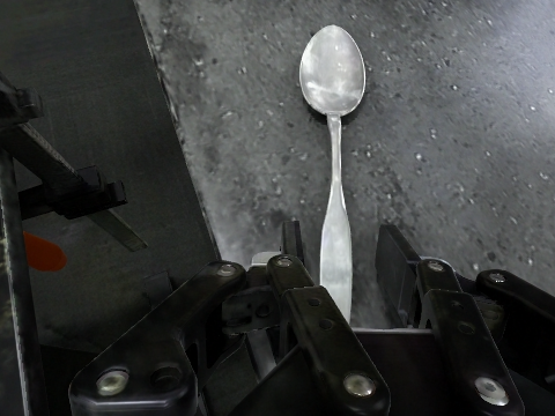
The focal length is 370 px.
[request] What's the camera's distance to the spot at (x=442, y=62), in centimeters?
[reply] 23.5
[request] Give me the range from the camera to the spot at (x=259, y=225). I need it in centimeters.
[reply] 18.5
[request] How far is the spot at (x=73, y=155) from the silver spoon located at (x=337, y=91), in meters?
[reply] 1.313
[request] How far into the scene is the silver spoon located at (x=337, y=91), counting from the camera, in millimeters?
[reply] 219
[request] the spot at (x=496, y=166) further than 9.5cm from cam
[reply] Yes
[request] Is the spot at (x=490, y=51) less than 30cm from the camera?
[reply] Yes
